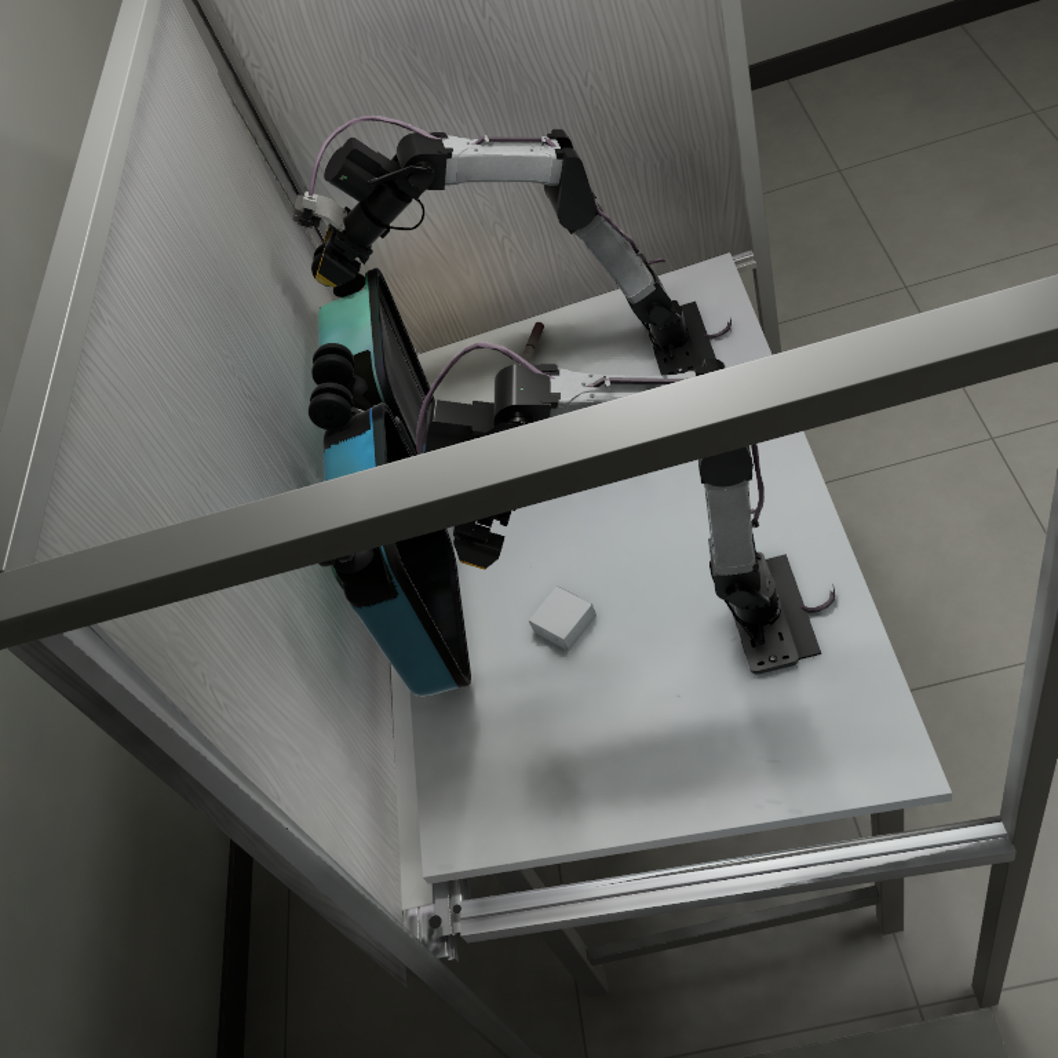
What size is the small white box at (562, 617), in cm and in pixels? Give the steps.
True size ≈ 8.3 cm
Opposite edges: (545, 639), (579, 596)
Size in the image = √((579 - 545)² + (639 - 596)²) = 55 px
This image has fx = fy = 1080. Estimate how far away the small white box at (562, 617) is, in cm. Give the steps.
Distance = focal length × true size / size in the image = 1080 × 8.3 / 55 = 163.0 cm
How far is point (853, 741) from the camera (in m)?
1.428
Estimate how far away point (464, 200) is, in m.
1.991
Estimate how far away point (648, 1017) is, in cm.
200.6
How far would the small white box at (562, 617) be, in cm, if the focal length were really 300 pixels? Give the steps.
Distance = focal length × true size / size in the image = 300 × 8.3 / 55 = 45.3 cm
